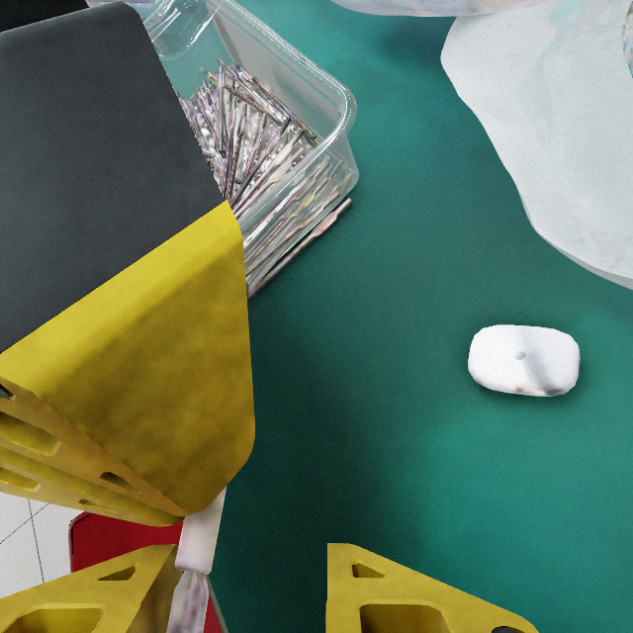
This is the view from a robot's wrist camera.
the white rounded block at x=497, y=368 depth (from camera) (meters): 0.185
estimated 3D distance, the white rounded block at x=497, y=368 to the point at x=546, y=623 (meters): 0.075
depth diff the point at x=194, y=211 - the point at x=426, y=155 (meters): -0.177
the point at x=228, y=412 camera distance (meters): 0.079
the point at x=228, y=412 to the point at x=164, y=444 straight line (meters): 0.012
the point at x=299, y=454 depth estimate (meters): 0.218
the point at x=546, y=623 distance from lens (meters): 0.161
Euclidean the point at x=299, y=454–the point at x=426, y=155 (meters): 0.139
